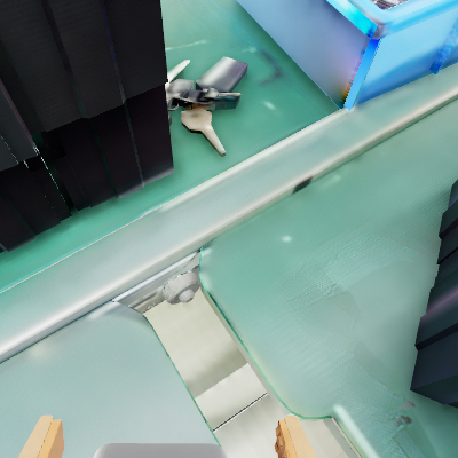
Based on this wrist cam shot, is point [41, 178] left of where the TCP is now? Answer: Yes
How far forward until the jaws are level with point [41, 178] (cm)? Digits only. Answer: 19.7
